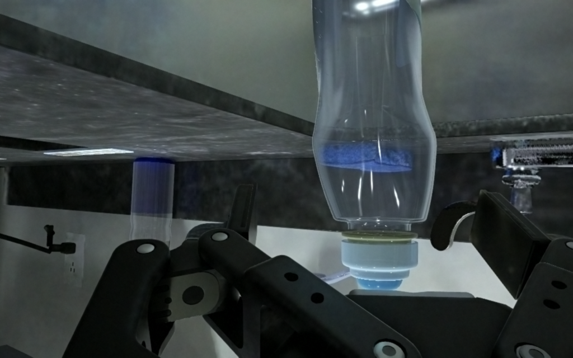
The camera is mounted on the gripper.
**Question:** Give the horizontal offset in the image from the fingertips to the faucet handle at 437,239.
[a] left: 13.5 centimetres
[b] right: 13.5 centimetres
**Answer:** b

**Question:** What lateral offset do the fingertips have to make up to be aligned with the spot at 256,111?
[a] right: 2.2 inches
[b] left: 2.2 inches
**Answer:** b

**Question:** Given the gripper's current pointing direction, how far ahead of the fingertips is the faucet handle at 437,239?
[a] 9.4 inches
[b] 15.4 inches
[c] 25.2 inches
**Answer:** a

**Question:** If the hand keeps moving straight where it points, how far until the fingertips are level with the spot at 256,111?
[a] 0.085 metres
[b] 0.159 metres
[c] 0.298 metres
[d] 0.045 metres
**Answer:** b

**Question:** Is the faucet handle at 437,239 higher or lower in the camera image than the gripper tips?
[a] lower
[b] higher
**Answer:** a

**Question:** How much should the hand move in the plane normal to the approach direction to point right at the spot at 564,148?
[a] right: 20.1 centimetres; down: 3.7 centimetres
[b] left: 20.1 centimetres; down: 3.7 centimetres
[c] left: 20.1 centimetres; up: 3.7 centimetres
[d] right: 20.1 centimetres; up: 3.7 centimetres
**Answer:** a

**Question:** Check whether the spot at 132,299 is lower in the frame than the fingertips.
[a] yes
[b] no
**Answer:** a

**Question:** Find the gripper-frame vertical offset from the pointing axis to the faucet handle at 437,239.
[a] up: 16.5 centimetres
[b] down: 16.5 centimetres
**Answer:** b

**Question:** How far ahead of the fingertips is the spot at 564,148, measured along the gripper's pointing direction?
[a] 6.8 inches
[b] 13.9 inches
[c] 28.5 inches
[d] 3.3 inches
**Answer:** a

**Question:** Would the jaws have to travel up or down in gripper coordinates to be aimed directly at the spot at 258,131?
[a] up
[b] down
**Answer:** b

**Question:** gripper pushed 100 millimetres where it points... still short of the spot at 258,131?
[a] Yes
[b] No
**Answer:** a

